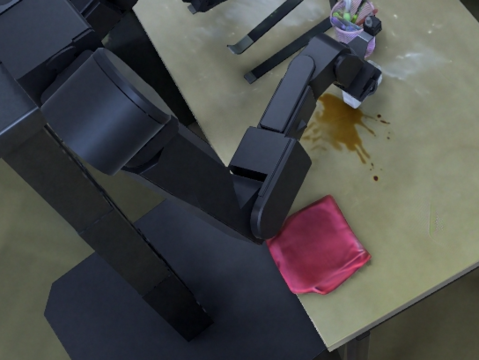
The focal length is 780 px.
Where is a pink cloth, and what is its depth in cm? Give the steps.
Position in the image: (325, 253)
Endpoints: (292, 213), (339, 285)
Span in pixels = √((339 − 292)² + (285 − 213)²) = 86 px
True span ≈ 16.6 cm
Depth = focal length × true span / span in pixels = 780 × 16.6 / 86 = 150.6 cm
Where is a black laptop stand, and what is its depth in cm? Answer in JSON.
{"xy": [322, 28], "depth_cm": 164.4}
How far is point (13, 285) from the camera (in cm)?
238.1
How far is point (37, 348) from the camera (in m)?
2.28
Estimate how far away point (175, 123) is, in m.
0.99
